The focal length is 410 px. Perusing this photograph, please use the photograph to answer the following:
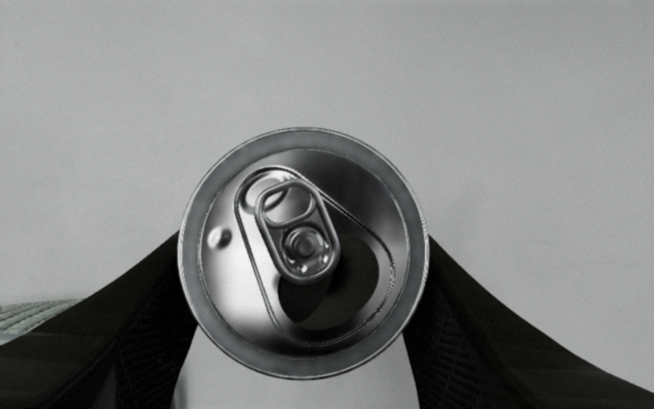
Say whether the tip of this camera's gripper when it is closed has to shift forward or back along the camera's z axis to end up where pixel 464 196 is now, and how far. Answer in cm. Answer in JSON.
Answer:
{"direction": "forward", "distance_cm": 21.6}

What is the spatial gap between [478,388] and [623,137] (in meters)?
0.38

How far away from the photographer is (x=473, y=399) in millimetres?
67

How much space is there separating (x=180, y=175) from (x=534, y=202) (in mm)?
291

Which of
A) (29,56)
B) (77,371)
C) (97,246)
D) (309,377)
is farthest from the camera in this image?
(29,56)

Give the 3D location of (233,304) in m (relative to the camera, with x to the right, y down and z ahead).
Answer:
(-0.020, 0.022, 0.087)

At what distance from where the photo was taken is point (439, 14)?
1.176ft

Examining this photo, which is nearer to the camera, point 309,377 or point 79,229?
point 309,377

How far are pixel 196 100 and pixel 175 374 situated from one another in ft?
0.92

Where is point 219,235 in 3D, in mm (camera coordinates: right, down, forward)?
(-24, 7, 90)

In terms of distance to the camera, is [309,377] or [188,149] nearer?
[309,377]

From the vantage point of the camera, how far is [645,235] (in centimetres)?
33.6

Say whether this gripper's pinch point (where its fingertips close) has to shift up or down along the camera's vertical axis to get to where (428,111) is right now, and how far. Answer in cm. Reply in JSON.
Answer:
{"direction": "up", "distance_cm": 9.3}

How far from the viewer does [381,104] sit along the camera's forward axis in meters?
0.34

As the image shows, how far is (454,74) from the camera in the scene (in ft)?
1.15

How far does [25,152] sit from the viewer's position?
32.4 cm

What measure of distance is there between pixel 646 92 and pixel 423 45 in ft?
0.66

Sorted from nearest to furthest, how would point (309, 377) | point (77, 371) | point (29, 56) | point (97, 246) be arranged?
point (77, 371), point (309, 377), point (97, 246), point (29, 56)

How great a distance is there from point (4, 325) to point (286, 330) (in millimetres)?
215

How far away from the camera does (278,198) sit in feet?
0.30

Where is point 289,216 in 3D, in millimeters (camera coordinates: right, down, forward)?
(-8, 3, 91)

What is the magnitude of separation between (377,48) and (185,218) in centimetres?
30.8

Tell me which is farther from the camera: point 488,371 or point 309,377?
point 309,377

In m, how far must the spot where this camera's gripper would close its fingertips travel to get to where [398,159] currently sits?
0.23

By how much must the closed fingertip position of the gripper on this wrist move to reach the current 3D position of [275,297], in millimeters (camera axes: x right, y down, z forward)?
(-5, 6, -31)

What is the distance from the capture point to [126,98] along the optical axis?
33.5 centimetres

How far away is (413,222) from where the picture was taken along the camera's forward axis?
0.300ft
